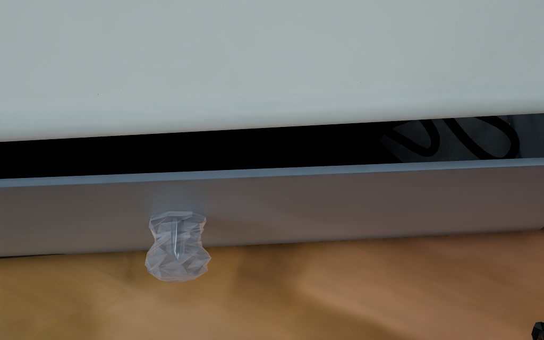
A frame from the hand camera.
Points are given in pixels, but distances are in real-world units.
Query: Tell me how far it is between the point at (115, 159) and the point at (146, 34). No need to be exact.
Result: 4 centimetres
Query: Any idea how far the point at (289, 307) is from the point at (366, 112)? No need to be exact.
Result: 8 centimetres
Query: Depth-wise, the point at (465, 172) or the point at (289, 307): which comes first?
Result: the point at (465, 172)
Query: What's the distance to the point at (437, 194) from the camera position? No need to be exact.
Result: 16 centimetres
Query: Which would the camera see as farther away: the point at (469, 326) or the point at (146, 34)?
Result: the point at (469, 326)
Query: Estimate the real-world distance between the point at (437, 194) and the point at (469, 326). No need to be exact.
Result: 5 centimetres
